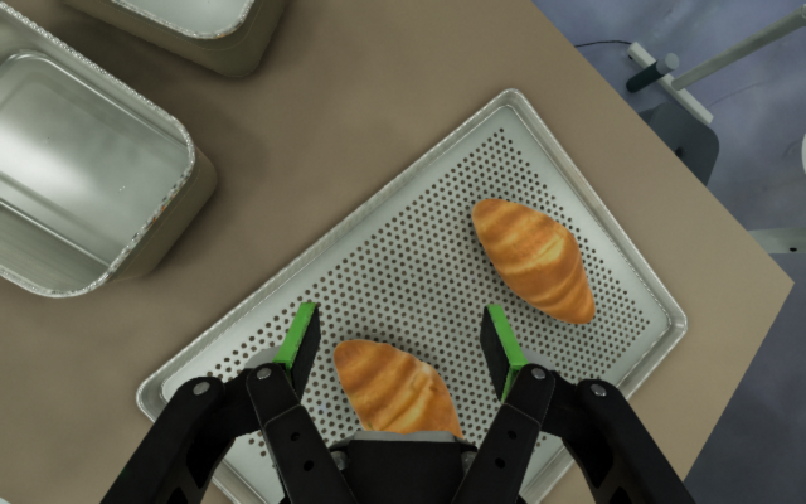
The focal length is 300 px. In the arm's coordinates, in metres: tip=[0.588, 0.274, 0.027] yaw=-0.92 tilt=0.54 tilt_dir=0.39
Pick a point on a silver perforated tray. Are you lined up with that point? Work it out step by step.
Silver perforated tray: pixel (251, 319)
Where the gripper would land: (380, 289)
Offset right in the image ~ -0.105 m
Offset up in the image ~ -0.026 m
Image right, in the arm's axes = (cos(yaw), sin(yaw)) = (cos(-0.92), sin(-0.92)) = (0.606, -0.796)
Image up, in the arm's axes = (-sin(yaw), cos(yaw)) = (0.796, 0.606)
Move = offset right * image right + offset up * image up = -0.105 * (0.606, -0.796) + (-0.026) * (0.796, 0.606) = (-0.084, 0.068) m
Goal = tip + move = (0.588, 0.274) + (-0.084, 0.068) = (0.504, 0.342) m
Distance to move = sqrt((-0.084)**2 + 0.068**2) = 0.108 m
Lined up (within 0.02 m)? 0.108 >= 0.02, so no
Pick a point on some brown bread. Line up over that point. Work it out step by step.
Brown bread: pixel (534, 245)
Where the gripper would land: (380, 289)
Offset right in the image ~ 0.121 m
Offset up in the image ~ 0.040 m
Image right, in the arm's axes = (cos(yaw), sin(yaw)) = (cos(-0.92), sin(-0.92)) = (0.606, -0.796)
Image up, in the arm's axes = (-sin(yaw), cos(yaw)) = (0.796, 0.606)
Move = offset right * image right + offset up * image up = 0.121 * (0.606, -0.796) + 0.040 * (0.796, 0.606) = (0.105, -0.072) m
Goal = tip + move = (0.588, 0.274) + (0.105, -0.072) = (0.693, 0.202) m
Distance to move = sqrt(0.105**2 + (-0.072)**2) = 0.127 m
Lined up to begin with (within 0.02 m)? 0.127 >= 0.02, so no
